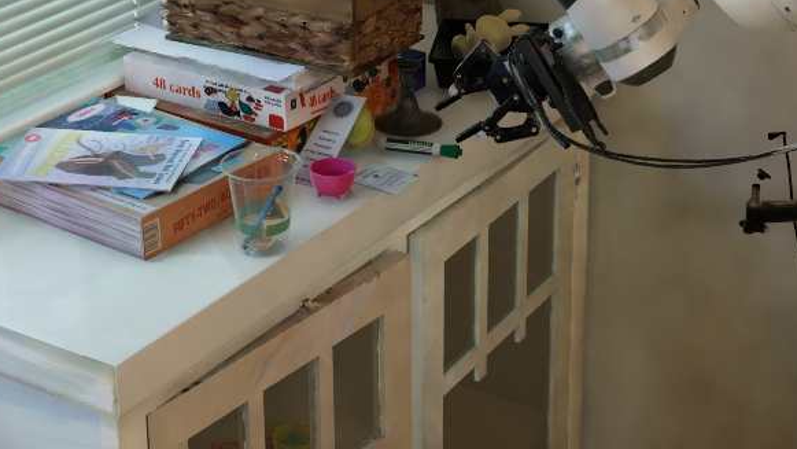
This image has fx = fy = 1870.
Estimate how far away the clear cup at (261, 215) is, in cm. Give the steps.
Actual size ~ 13.0 cm
Edge pixels: (261, 146), (261, 256)
Size in pixels = 256 - 146 = 110 px
Depth = focal length * actual size / size in pixels = 1870 * 13.0 / 110 = 221.0 cm
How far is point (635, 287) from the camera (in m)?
2.969
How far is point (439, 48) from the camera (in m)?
2.724
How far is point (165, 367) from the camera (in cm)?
202.8
